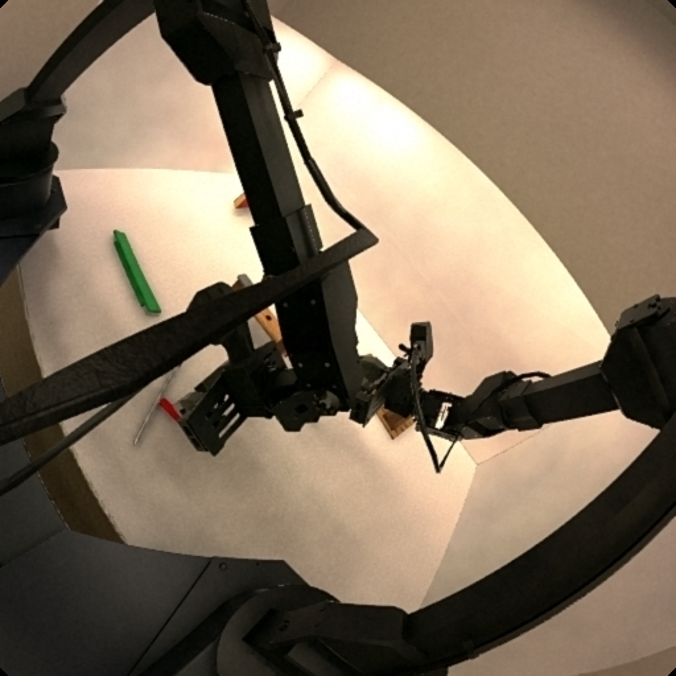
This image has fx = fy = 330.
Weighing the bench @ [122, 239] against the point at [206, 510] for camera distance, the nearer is the point at [206, 510].
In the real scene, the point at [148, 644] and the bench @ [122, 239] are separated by 0.573m, point to point.
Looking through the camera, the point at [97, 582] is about 0.152m away.
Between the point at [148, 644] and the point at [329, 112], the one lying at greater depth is the point at [329, 112].
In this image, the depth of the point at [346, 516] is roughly 0.455m.
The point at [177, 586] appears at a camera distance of 0.192m.
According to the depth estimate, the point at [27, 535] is 0.137m from the camera.
